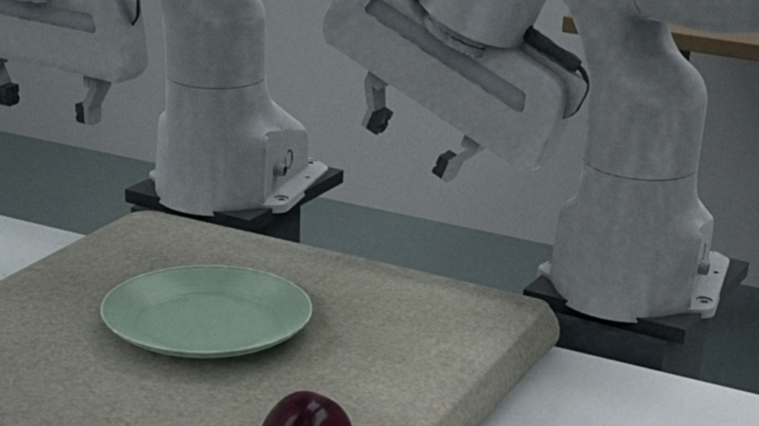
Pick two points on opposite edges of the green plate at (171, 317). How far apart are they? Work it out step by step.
Real size ~ 18.1 cm
Edges: (100, 311), (312, 311)
Size in pixels = 312 - 100 = 212 px
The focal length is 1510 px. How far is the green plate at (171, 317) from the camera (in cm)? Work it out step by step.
Distance = focal length * real size / size in pixels = 1510 * 18.1 / 212 = 128.9 cm
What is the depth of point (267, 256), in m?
1.458
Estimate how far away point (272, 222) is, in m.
1.722
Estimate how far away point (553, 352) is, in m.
1.416
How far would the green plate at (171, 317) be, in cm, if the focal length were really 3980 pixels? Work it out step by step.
Distance = focal length * real size / size in pixels = 3980 * 18.1 / 212 = 339.8 cm
